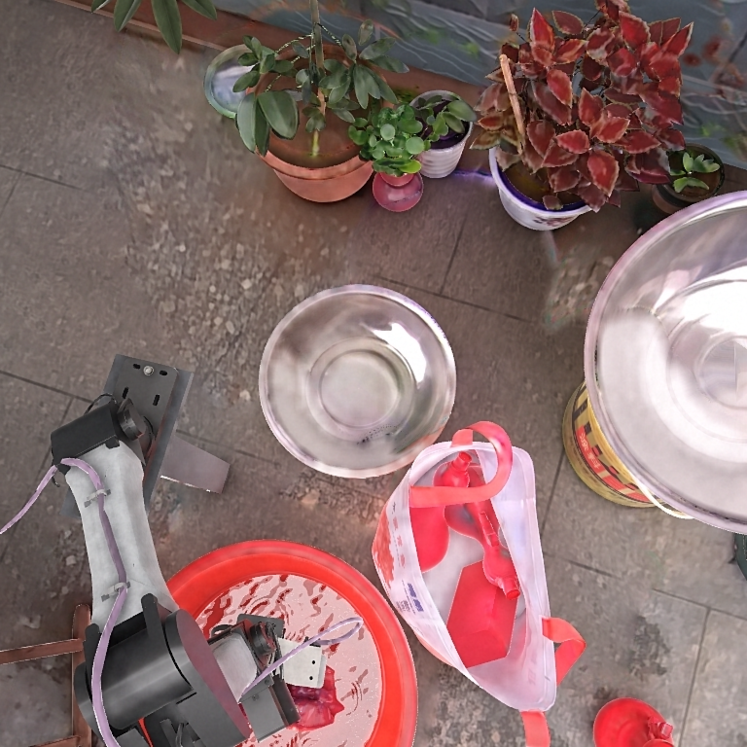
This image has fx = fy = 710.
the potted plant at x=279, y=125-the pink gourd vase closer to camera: The potted plant
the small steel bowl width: 34.5 cm
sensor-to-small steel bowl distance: 133.2 cm
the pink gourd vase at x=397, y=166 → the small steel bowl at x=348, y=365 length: 37.2 cm
